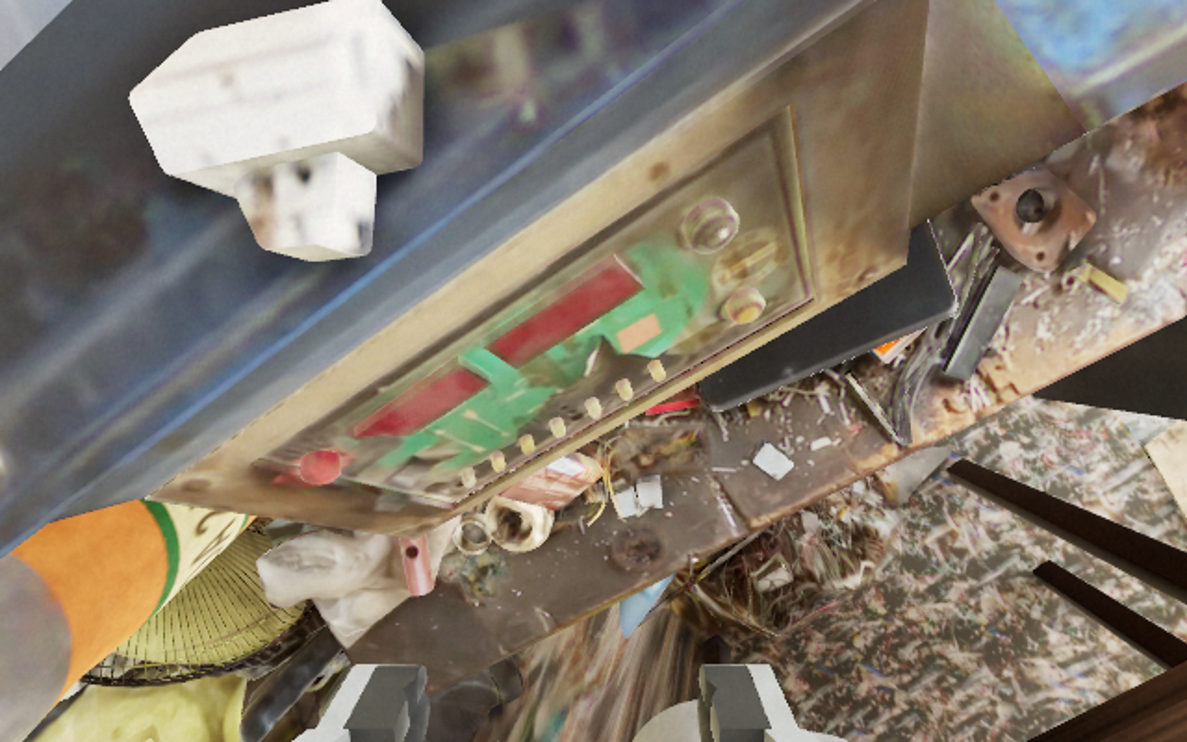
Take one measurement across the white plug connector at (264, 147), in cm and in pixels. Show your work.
True span ≈ 4.9 cm
Edges: (165, 171), (422, 110)
Apparent span = √((422 − 165)² + (171 − 110)²) = 264 px
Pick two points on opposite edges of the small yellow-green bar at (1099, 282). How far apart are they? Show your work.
True span ≈ 3.6 cm
Edges: (1075, 267), (1125, 298)
Apparent span = √((1125 − 1075)² + (298 − 267)²) = 59 px
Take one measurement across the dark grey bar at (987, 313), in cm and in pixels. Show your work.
True span ≈ 7.1 cm
Edges: (955, 376), (1010, 271)
Apparent span = √((1010 − 955)² + (376 − 271)²) = 119 px
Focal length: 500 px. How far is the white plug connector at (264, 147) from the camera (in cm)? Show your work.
Depth = focal length × true span ÷ apparent span = 500 × 4.9 ÷ 264 = 9.3 cm
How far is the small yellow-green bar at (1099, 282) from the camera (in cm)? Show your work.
Depth = focal length × true span ÷ apparent span = 500 × 3.6 ÷ 59 = 30.5 cm
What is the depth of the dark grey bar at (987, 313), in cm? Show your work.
Depth = focal length × true span ÷ apparent span = 500 × 7.1 ÷ 119 = 29.8 cm
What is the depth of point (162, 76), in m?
0.094
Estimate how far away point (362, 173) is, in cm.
10.0
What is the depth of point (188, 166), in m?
0.094
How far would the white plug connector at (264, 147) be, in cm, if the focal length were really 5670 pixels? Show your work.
Depth = focal length × true span ÷ apparent span = 5670 × 4.9 ÷ 264 = 105.2 cm
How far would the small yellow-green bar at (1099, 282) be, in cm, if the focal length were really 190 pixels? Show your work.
Depth = focal length × true span ÷ apparent span = 190 × 3.6 ÷ 59 = 11.6 cm
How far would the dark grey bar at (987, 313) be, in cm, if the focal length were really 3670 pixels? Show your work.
Depth = focal length × true span ÷ apparent span = 3670 × 7.1 ÷ 119 = 219.0 cm
